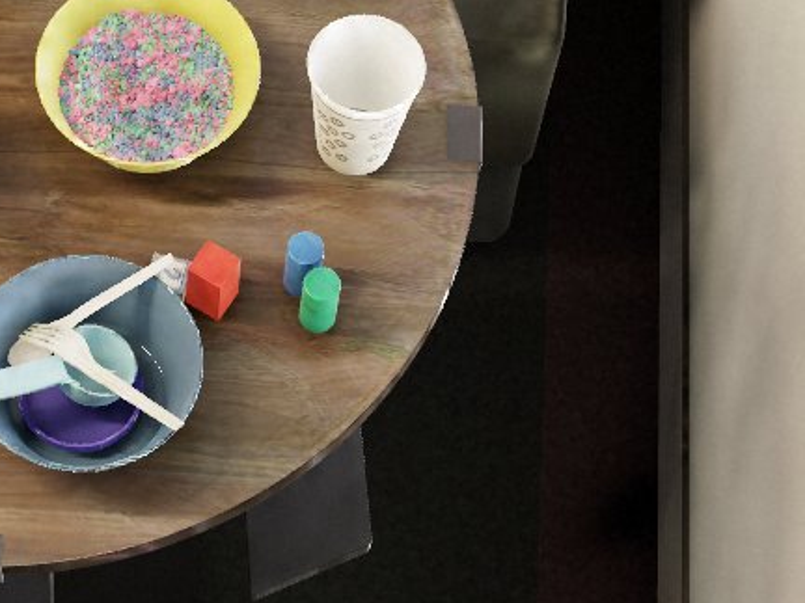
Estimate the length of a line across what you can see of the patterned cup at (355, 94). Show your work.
True size ≈ 7.8 cm
Edges: (313, 94), (415, 94)
Apparent size = 415 - 313 = 102 px
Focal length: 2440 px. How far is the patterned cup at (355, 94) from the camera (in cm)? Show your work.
Depth = focal length · true size / apparent size = 2440 · 7.8 / 102 = 186.6 cm
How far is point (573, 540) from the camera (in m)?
2.928
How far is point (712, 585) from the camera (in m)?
2.601
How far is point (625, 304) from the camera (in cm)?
307.2
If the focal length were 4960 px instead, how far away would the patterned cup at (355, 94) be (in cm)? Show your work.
Depth = focal length · true size / apparent size = 4960 · 7.8 / 102 = 379.3 cm
